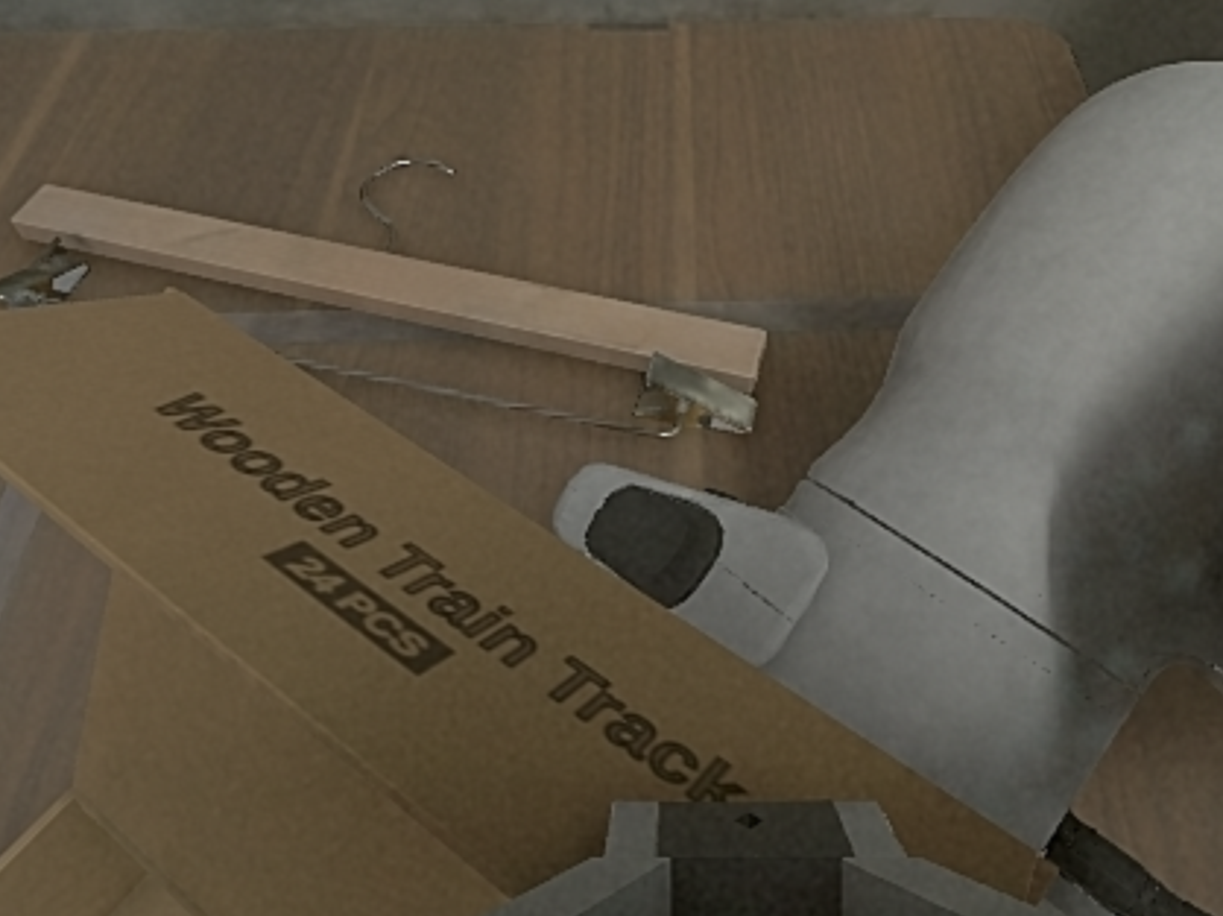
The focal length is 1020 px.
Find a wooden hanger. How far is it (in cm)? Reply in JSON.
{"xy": [612, 332], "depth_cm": 42.8}
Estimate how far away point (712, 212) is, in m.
0.49
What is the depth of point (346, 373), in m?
0.42
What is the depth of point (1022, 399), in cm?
20.5
